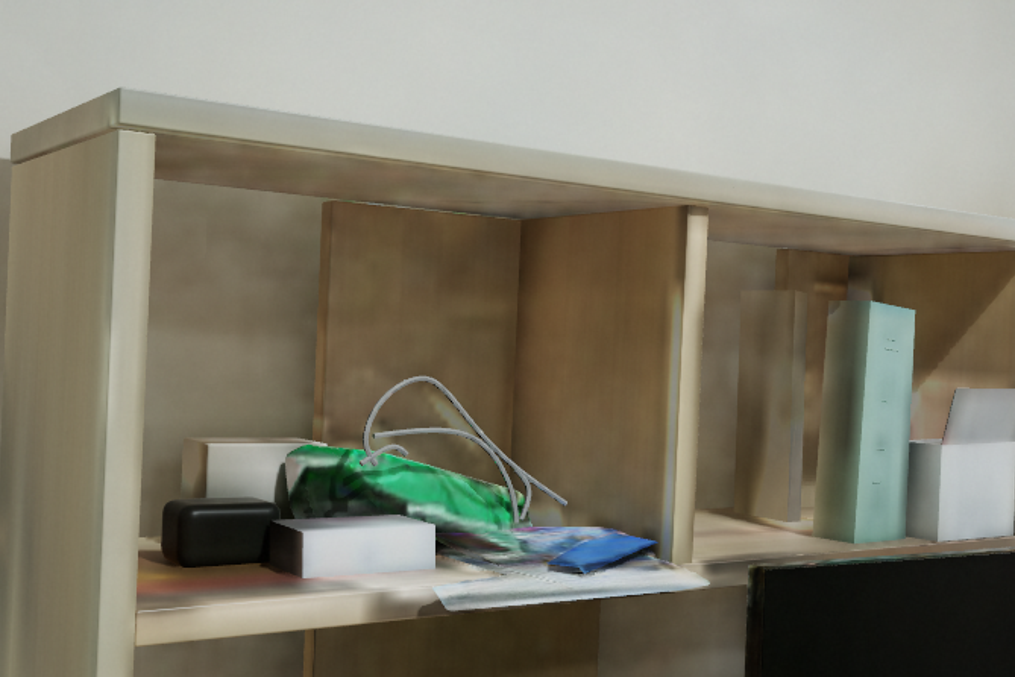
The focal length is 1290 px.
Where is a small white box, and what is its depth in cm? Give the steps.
Pixel: (289, 547)
Opposite edges: (270, 549), (435, 542)
Size in pixels = sqrt((435 - 270)**2 + (549 - 542)**2) = 165 px
Real size ~ 10.5 cm
Distance from the camera = focal length * real size / size in pixels = 1290 * 10.5 / 165 = 82.1 cm
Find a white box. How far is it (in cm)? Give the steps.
Pixel: (941, 494)
Opposite edges: (961, 538), (967, 388)
Size in pixels = sqrt((967 - 961)**2 + (538 - 388)**2) = 150 px
Real size ~ 12.8 cm
Distance from the camera = focal length * real size / size in pixels = 1290 * 12.8 / 150 = 110.1 cm
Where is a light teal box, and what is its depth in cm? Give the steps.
Pixel: (864, 434)
Opposite edges: (858, 543), (869, 300)
Size in pixels = sqrt((869 - 858)**2 + (543 - 300)**2) = 243 px
Real size ~ 19.5 cm
Distance from the camera = focal length * real size / size in pixels = 1290 * 19.5 / 243 = 103.5 cm
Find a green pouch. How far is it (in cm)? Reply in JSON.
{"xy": [317, 494], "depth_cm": 86.8}
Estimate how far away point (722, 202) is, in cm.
90.3
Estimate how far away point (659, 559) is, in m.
0.90
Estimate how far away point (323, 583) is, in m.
0.78
